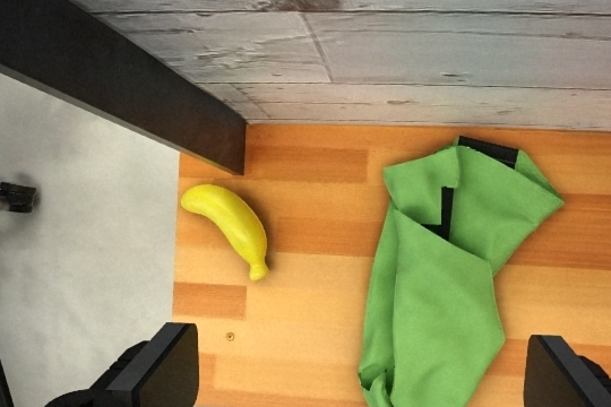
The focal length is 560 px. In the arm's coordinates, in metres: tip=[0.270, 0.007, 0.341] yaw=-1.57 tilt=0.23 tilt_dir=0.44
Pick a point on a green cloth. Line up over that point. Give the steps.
Green cloth: at (448, 202)
Where the gripper would land: (398, 267)
Error right in the picture ≈ 0.037 m
Error up in the picture ≈ 0.051 m
Picture right, in the arm's axes = (cos(yaw), sin(yaw)) = (cos(-1.57), sin(-1.57)) = (0.001, -1.000)
Picture up, in the arm's axes = (-sin(yaw), cos(yaw)) = (1.000, 0.001)
Move = error right · picture right + error up · picture up = 0.037 · (0.001, -1.000) + 0.051 · (1.000, 0.001) = (0.051, -0.037) m
Target = tip + move = (0.270, 0.007) + (0.051, -0.037) = (0.321, -0.030) m
Length of the move = √(0.051² + (-0.037)²) = 0.063 m
Lined up before moving (within 0.02 m)? 0.063 ≥ 0.02, so no
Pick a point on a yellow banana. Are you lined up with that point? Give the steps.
Yellow banana: at (226, 209)
Where the gripper would land: (398, 267)
Error right in the picture ≈ -0.137 m
Error up in the picture ≈ 0.040 m
Picture right, in the arm's axes = (cos(yaw), sin(yaw)) = (cos(-1.57), sin(-1.57)) = (0.001, -1.000)
Picture up, in the arm's axes = (-sin(yaw), cos(yaw)) = (1.000, 0.001)
Move = error right · picture right + error up · picture up = -0.137 · (0.001, -1.000) + 0.040 · (1.000, 0.001) = (0.040, 0.137) m
Target = tip + move = (0.270, 0.007) + (0.040, 0.137) = (0.310, 0.144) m
Length of the move = √(0.040² + 0.137²) = 0.143 m
Lined up (within 0.02 m)? 0.143 ≥ 0.02, so no
